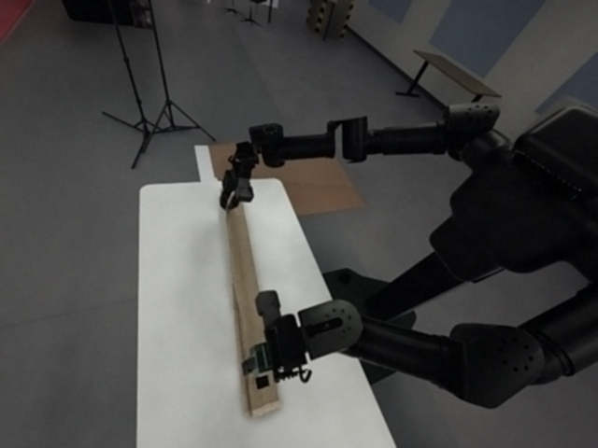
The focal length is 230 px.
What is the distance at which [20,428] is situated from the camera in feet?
3.221

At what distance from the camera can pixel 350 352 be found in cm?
40.0

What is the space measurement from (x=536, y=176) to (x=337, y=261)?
153.4 centimetres

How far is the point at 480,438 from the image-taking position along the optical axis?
54.70 inches

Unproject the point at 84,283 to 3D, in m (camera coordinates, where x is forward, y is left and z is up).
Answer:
(1.358, 1.265, -0.350)

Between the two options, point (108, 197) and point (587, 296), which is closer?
point (587, 296)

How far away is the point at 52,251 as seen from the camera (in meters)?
1.417

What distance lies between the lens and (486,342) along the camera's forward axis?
0.345 metres

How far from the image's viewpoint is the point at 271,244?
916mm

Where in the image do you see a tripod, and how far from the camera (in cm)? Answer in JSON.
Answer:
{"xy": [139, 102], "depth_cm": 196.1}

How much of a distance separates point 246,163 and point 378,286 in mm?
1188

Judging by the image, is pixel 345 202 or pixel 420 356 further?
pixel 345 202

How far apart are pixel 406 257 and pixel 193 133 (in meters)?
2.444

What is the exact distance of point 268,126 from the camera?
68.4 centimetres

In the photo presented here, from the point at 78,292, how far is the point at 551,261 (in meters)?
2.009

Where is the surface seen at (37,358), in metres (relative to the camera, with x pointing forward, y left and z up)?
(1.121, 1.272, -0.657)

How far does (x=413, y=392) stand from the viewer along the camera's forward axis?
1.448m

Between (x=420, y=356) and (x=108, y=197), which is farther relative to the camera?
(x=108, y=197)
